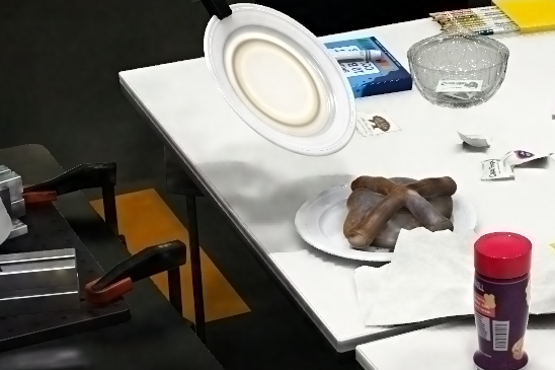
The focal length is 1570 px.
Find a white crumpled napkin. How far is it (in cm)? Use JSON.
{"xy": [425, 279], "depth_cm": 151.3}
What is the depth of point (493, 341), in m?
1.369
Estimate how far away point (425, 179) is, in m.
1.627
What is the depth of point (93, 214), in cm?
168.4
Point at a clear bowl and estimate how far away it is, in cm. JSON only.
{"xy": [454, 84], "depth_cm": 187.6}
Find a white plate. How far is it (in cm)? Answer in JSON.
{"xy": [242, 60], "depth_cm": 161.5}
